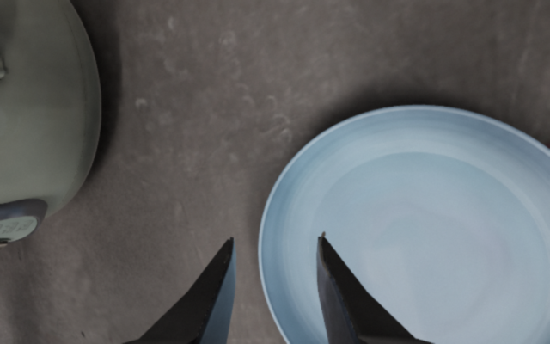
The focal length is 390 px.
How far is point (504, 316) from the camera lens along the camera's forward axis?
0.23m

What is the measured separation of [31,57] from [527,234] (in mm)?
334

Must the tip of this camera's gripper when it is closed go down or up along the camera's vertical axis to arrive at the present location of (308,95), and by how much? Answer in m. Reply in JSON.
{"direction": "up", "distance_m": 0.082}

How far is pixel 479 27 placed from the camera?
214mm

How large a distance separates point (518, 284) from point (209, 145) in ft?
0.73

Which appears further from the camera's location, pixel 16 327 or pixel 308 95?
pixel 16 327

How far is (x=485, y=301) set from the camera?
23.0 centimetres

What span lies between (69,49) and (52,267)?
25.0cm

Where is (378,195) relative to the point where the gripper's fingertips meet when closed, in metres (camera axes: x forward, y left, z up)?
(0.088, -0.065, 0.016)

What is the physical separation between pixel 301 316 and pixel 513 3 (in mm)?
231

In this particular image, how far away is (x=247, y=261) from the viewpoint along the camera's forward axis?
308 millimetres

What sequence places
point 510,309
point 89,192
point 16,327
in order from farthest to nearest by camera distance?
1. point 16,327
2. point 89,192
3. point 510,309

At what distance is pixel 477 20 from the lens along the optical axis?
8.45 inches

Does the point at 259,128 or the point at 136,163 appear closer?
the point at 259,128

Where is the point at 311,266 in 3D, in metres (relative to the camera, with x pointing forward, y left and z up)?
(0.278, -0.026, -0.067)

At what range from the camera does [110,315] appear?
394 millimetres

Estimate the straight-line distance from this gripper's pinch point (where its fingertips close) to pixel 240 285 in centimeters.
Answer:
16.7

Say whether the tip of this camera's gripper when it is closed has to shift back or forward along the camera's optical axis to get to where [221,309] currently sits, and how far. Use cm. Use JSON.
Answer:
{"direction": "back", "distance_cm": 3.3}

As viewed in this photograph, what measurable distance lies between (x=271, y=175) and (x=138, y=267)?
0.558 feet

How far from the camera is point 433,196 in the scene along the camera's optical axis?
23.4 cm

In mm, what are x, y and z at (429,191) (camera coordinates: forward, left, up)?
(235, -92, -12)

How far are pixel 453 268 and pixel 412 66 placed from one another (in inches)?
4.84

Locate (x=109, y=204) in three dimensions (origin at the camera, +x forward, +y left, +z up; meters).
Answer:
(0.370, 0.156, -0.030)

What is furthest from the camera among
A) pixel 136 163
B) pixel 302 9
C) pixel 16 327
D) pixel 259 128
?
pixel 16 327

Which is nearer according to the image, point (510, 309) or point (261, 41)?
point (510, 309)

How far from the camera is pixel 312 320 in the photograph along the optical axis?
28.0 cm

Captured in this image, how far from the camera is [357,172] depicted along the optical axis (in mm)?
253
